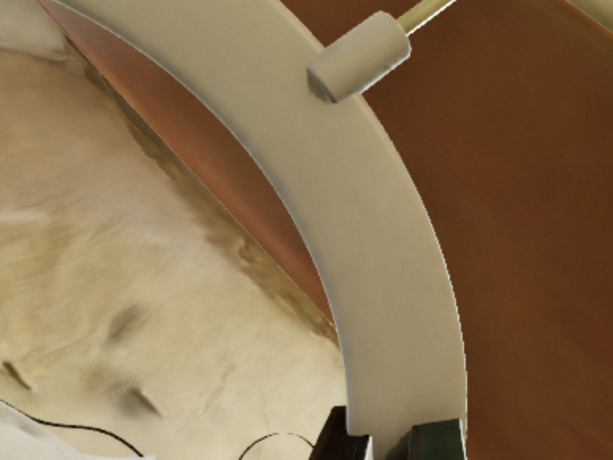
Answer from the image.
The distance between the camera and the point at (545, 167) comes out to 109 mm.
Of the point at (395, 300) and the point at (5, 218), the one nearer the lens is the point at (395, 300).
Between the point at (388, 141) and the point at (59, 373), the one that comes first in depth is the point at (388, 141).
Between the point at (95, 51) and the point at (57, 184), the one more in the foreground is the point at (95, 51).
